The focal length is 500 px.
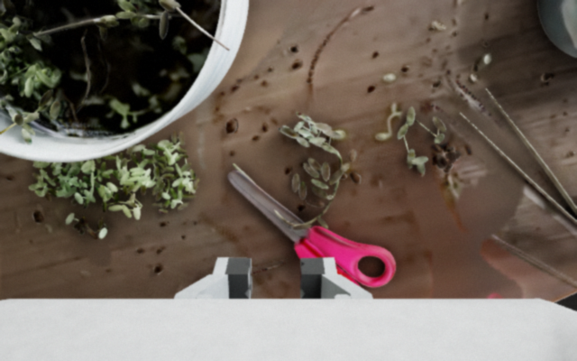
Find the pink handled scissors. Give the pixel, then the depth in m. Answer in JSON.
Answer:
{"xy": [320, 239], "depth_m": 0.342}

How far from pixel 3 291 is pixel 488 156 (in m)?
0.354

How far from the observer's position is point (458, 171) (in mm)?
336

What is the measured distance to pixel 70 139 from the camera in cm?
27.2

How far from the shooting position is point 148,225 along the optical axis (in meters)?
0.349

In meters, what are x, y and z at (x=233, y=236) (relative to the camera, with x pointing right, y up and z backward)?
(-0.039, -0.039, -0.351)

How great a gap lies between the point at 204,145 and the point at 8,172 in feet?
0.440

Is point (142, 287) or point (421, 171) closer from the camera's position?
point (421, 171)

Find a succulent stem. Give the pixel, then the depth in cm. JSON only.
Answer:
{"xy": [328, 133], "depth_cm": 31.0}

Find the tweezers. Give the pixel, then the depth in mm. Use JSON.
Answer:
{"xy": [522, 138], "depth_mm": 322}

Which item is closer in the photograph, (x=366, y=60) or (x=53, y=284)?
(x=366, y=60)

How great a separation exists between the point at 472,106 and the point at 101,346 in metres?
0.266

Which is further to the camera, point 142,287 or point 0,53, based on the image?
point 142,287

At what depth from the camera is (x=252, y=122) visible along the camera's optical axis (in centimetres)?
32.7

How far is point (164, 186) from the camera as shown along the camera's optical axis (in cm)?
33.8

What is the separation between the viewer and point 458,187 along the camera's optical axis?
339 mm

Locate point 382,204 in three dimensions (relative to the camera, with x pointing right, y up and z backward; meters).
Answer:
(0.064, -0.016, -0.343)

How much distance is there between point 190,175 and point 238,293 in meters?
0.146

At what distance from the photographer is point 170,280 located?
14.22 inches

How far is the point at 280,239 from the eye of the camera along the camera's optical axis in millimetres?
351
